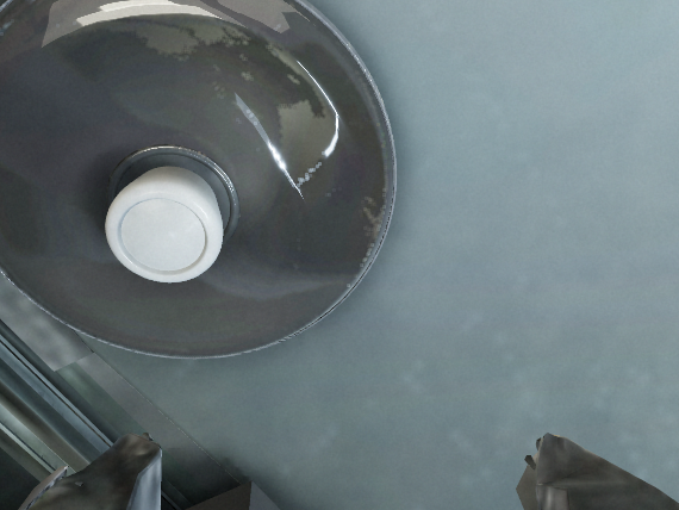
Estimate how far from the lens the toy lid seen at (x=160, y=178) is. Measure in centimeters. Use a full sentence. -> The toy lid seen at (x=160, y=178) sits 17.0 centimeters from the camera.
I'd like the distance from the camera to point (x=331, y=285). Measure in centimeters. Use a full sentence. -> Seen from the camera, point (x=331, y=285) lies at a depth of 20.5 centimeters.
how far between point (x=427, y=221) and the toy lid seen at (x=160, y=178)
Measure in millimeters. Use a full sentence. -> Point (x=427, y=221) and the toy lid seen at (x=160, y=178) are 78 millimeters apart.
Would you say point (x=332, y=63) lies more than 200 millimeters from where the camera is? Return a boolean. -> False
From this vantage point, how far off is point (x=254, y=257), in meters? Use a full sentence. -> Along the camera's viewing axis, point (x=254, y=257) is 0.196 meters out.
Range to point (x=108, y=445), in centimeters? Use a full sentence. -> The z-distance from the camera to point (x=108, y=445) is 24.8 centimeters.
